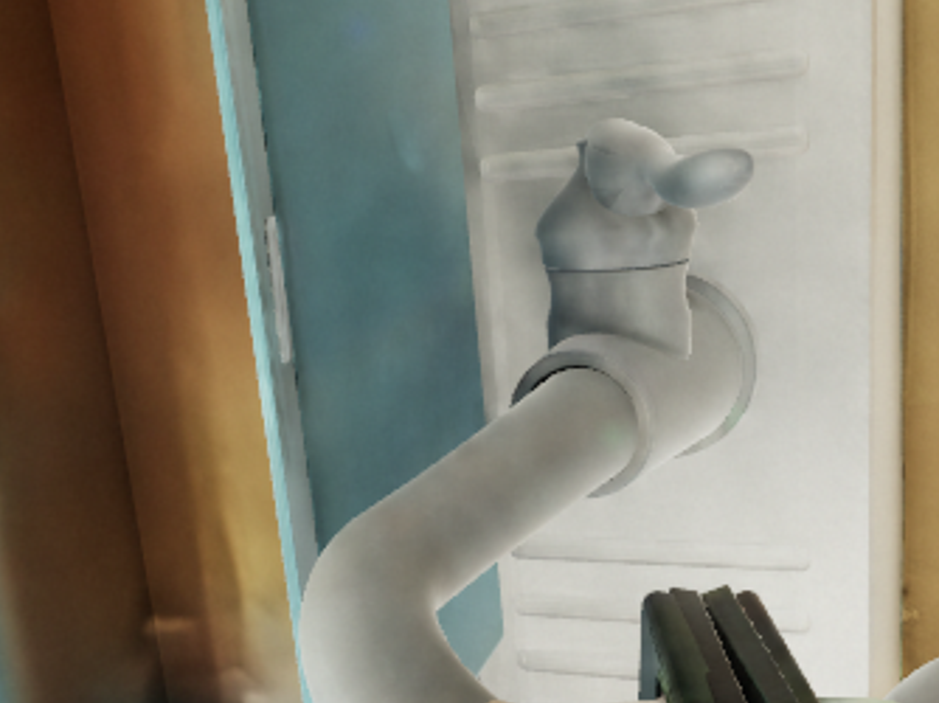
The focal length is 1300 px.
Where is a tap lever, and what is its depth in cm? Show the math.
Position in the image: (619, 195)
Opposite edges: (628, 266), (660, 135)
Span in the image = sqrt((660 - 628)^2 + (266 - 135)^2) = 135 px
Real span ≈ 2.8 cm
Depth = focal length * real span / span in the image = 1300 * 2.8 / 135 = 27.0 cm
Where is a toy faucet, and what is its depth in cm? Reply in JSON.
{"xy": [420, 541], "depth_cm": 19.6}
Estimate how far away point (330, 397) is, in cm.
24.4
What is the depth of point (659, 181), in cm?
25.7
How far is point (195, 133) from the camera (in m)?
0.273
